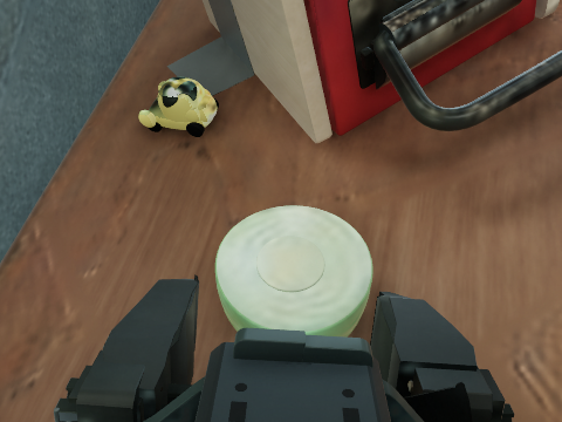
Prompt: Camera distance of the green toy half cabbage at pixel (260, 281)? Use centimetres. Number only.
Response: 18.3

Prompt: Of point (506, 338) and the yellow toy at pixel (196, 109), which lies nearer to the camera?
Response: point (506, 338)

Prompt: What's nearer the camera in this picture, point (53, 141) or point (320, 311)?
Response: point (320, 311)

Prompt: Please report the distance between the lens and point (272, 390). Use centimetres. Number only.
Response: 8.7

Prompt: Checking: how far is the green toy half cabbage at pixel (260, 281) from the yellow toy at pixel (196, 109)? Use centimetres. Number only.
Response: 12.1

